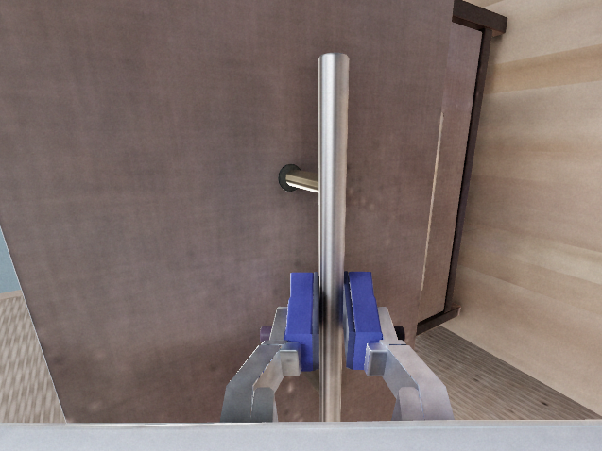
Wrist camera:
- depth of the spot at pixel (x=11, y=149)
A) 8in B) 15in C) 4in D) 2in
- C)
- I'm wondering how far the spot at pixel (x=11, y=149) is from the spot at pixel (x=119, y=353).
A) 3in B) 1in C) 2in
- A)
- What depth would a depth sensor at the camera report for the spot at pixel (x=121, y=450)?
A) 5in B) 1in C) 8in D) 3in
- D)
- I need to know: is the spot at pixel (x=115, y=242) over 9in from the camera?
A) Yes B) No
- B)
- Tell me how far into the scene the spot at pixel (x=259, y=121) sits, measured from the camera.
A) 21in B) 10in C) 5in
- C)
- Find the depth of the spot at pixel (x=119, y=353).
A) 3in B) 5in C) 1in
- B)
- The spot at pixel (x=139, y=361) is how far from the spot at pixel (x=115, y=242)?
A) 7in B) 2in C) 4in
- B)
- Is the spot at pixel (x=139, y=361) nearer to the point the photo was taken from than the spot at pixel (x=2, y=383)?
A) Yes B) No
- A)
